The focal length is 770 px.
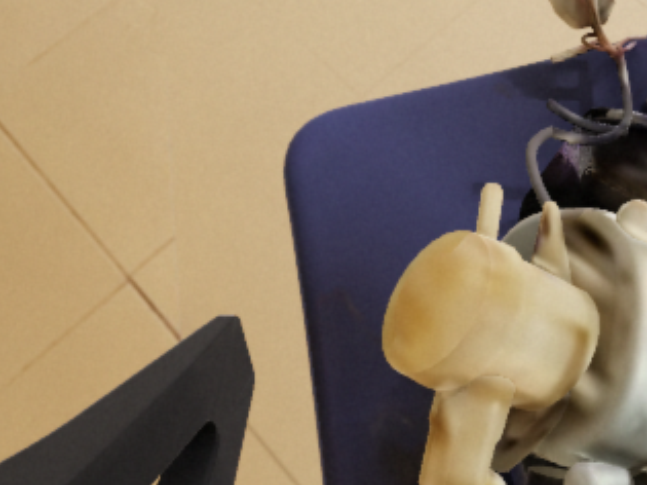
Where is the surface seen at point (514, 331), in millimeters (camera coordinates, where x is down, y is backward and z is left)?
(20, -166, -44)

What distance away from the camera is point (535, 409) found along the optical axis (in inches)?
7.21

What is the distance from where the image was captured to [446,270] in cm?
17.3

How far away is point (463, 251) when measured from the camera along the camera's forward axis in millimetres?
172

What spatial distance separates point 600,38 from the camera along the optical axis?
0.301 meters

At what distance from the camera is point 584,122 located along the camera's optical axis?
0.285 meters

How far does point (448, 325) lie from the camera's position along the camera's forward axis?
165 millimetres

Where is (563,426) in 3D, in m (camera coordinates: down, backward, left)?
(0.046, -0.185, -0.062)

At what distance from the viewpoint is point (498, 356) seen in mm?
167

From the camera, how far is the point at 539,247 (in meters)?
0.195
